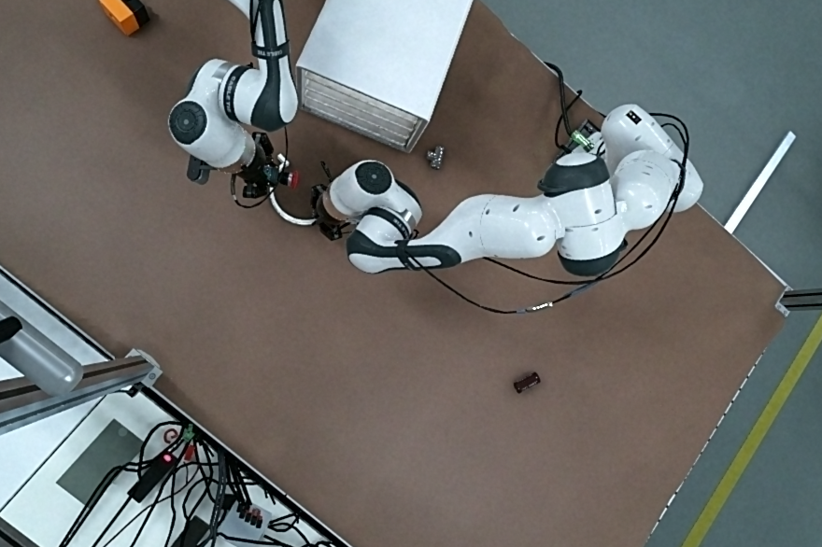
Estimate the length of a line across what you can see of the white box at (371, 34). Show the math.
Actual size ≈ 27.8 cm
Edge pixels: (321, 11), (447, 69)
Apparent size = √((447 - 321)² + (69 - 11)²) = 139 px
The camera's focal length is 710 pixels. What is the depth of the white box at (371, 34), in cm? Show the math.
Depth = focal length × actual size / apparent size = 710 × 27.8 / 139 = 142.0 cm
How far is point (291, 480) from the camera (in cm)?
155.7
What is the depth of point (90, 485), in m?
1.470
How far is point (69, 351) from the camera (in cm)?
150.5
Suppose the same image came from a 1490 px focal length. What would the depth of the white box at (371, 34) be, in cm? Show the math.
Depth = focal length × actual size / apparent size = 1490 × 27.8 / 139 = 298.0 cm
